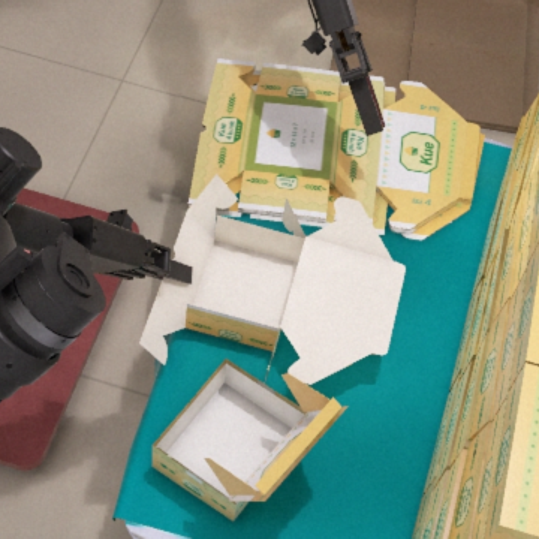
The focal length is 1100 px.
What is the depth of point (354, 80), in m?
1.413
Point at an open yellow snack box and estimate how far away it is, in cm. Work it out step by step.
Location: (258, 427)
Opposite edges: (192, 493), (292, 375)
Span in pixels = √((292 - 192)² + (493 - 375)²) = 155 px
Real span ≈ 19.0 cm
Distance from the camera = focal length · real span / span in pixels = 1100 · 19.0 / 155 = 134.8 cm
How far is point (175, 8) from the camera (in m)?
2.195
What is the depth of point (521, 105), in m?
2.114
